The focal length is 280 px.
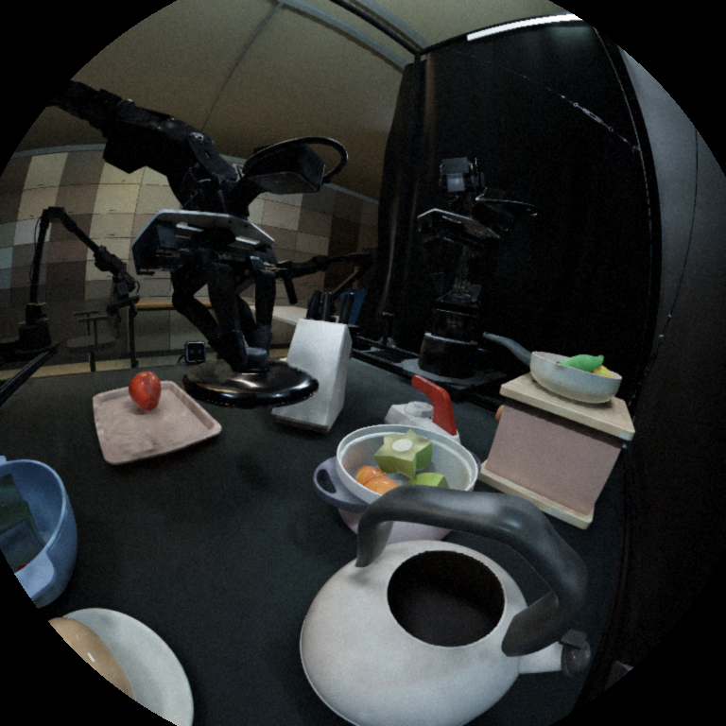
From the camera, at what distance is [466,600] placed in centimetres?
13.0

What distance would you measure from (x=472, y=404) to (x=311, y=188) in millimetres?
477

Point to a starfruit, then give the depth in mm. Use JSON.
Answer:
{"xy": [411, 455], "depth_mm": 221}

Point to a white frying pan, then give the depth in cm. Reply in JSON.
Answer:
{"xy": [543, 372], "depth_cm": 24.5}

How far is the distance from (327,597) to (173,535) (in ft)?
0.454

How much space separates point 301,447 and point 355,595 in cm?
23.1

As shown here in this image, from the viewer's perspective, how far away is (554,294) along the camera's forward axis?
21.20 inches

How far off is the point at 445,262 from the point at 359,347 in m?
0.762

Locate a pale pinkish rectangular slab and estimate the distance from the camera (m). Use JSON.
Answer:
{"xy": [129, 424], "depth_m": 0.264}

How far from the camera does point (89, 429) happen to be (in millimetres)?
228

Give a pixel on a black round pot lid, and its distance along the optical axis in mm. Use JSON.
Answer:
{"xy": [249, 386], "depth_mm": 180}

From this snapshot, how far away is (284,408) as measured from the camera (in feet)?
1.107

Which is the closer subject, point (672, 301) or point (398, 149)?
point (672, 301)

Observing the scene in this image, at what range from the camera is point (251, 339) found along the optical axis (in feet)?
0.755

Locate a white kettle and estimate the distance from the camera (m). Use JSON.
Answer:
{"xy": [423, 630], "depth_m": 0.110}

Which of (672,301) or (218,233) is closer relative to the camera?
(218,233)

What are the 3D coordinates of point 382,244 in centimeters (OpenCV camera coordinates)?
(7.7, -47.3, 105.2)

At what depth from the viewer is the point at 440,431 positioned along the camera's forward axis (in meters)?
0.329

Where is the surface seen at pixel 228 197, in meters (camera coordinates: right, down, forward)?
(-0.106, -0.130, 0.176)

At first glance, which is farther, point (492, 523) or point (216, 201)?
point (216, 201)

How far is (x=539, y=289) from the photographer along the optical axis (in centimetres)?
58.3

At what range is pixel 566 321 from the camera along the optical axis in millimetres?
513
